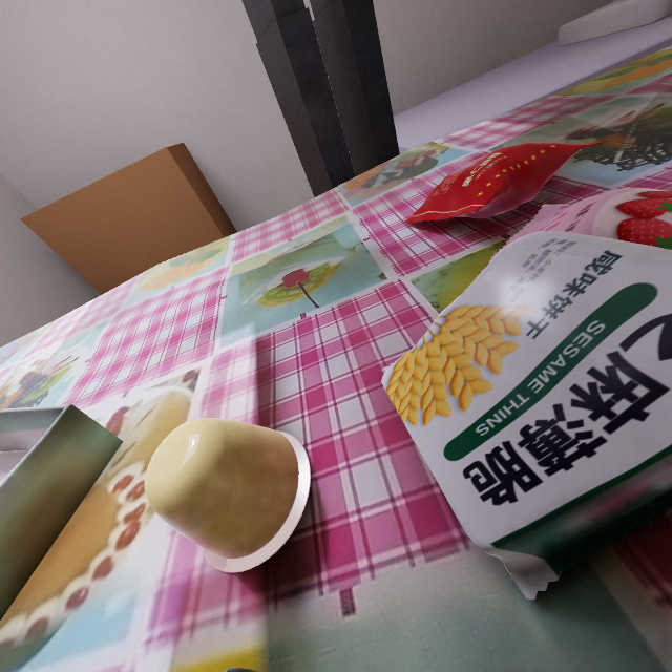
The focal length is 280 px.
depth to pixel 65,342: 0.28 m
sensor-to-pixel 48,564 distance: 0.11 m
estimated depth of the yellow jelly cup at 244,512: 0.08 m
